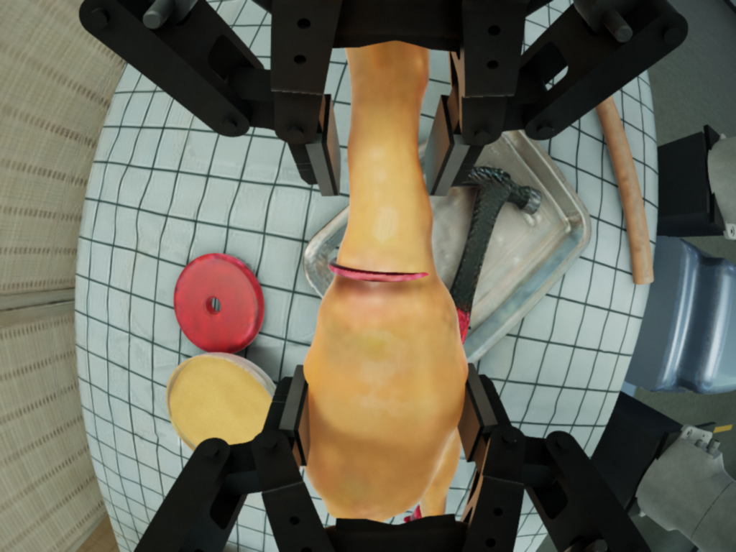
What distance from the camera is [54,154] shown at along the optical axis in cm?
27.6

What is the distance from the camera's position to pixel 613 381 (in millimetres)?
293

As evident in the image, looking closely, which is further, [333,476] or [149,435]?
[149,435]

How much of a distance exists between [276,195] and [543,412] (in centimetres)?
35.5

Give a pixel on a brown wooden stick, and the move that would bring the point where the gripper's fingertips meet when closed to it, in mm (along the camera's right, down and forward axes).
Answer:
(637, 218), offset (290, -110, 132)

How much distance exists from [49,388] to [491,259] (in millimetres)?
721

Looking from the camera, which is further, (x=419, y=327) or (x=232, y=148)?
(x=232, y=148)

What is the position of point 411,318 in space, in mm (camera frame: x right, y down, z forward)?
(14, 14, 103)

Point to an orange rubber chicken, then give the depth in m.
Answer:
[411, 353], 0.102 m

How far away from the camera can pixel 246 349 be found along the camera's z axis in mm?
292

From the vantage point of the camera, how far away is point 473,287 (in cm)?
25.8

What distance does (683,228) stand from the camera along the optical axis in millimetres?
391

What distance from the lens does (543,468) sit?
0.080 meters

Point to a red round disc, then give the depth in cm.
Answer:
(210, 271), 27.1 cm

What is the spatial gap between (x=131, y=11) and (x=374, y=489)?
154 mm

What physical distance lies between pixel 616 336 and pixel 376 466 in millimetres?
342

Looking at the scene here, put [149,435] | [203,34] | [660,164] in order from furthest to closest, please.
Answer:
1. [660,164]
2. [149,435]
3. [203,34]

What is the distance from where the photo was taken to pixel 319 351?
115 mm

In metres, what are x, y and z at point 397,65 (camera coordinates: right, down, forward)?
(0.010, -0.073, 0.094)

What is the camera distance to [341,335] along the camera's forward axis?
0.107 meters
